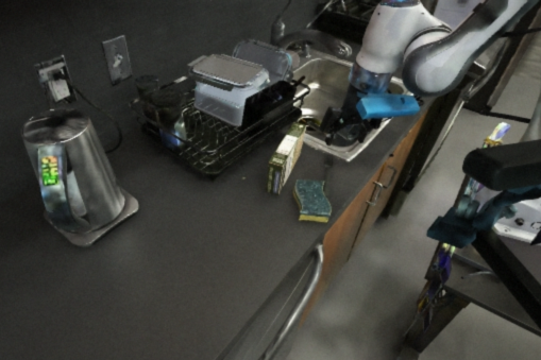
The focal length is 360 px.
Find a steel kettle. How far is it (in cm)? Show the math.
Pixel: (75, 142)
Edges: (44, 111), (97, 230)
Apparent size = sqrt((97 - 44)^2 + (230 - 111)^2) = 130 px
Real size: about 25.0 cm
Depth = focal length * real size / apparent size = 360 * 25.0 / 130 = 69.2 cm
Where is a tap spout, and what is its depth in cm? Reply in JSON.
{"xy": [332, 45], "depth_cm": 105.3}
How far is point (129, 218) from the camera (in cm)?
79.8
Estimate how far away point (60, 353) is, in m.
0.597
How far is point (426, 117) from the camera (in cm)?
150.4
